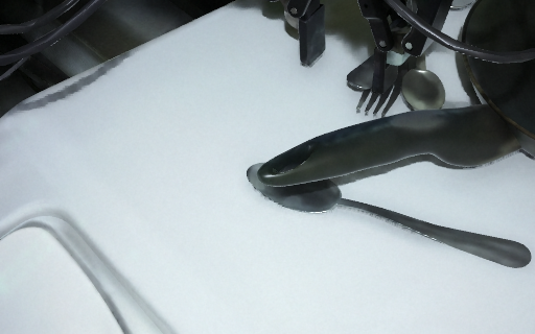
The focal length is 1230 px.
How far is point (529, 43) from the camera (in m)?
0.822
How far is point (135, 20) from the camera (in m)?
2.099
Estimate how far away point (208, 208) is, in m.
0.725
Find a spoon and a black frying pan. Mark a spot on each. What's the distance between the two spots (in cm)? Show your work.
Spoon: at (465, 241), depth ≈ 69.6 cm
Black frying pan: at (343, 156), depth ≈ 66.5 cm
Difference in the image plane ≈ 8.6 cm
Depth difference = 69.6 - 66.5 = 3.1 cm
Straight-line distance = √(difference in the image plane² + depth difference²) = √(8.6² + 3.1²) = 9.1 cm
